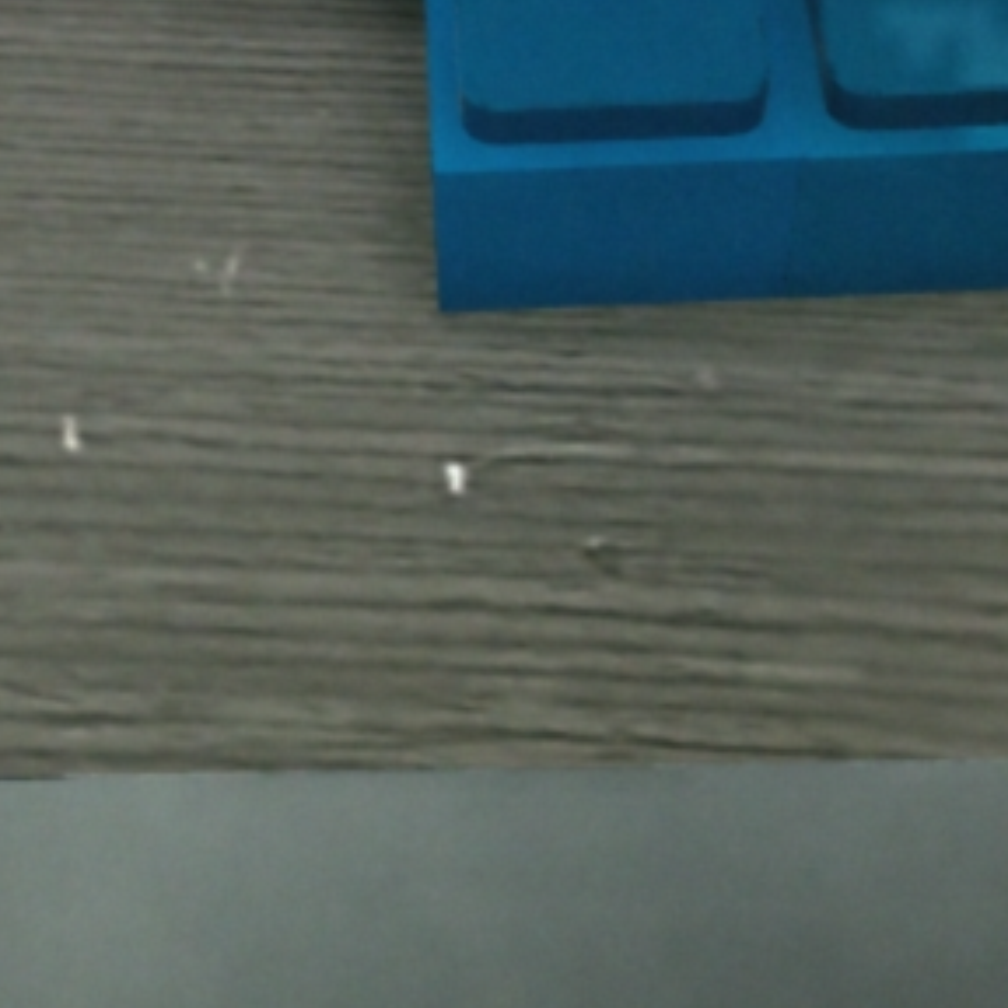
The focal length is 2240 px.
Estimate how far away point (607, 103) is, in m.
0.19
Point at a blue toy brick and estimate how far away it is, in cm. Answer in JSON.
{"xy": [547, 19], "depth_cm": 19.5}
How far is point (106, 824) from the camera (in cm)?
8.9
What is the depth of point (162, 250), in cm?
21.2
